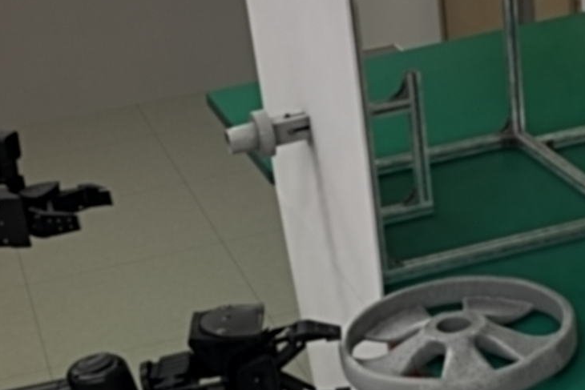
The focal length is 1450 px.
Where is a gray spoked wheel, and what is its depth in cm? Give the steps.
Location: (457, 330)
Edge pixels: (340, 361), (575, 322)
Span in pixels = sqrt((575 - 340)^2 + (361 - 322)^2) = 238 px
Actual span ≈ 28.6 cm
Depth = focal length * actual span / span in pixels = 1450 * 28.6 / 238 = 174.2 cm
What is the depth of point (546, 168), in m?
2.332
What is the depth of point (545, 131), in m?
2.487
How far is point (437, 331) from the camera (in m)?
1.773
